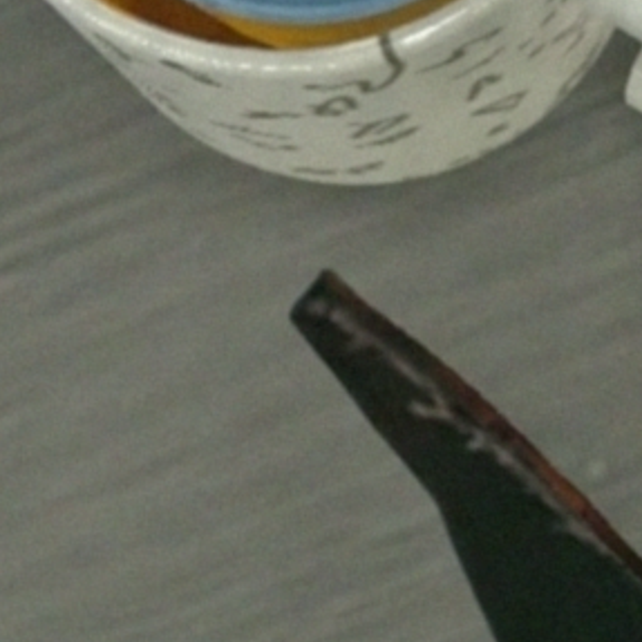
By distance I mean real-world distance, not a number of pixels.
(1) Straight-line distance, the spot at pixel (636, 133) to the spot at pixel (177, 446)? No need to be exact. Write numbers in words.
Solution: nine centimetres
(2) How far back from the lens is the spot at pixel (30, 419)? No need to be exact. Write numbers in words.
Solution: fifty-one centimetres
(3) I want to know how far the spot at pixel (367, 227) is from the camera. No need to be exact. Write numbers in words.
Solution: fifty-one centimetres
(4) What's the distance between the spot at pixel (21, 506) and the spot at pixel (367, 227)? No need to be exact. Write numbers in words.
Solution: seven centimetres
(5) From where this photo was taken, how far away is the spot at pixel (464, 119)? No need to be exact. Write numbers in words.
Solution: forty-six centimetres
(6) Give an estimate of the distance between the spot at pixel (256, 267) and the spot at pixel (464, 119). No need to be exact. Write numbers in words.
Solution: seven centimetres
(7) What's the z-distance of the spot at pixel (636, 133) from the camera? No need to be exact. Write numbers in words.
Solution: fifty-one centimetres
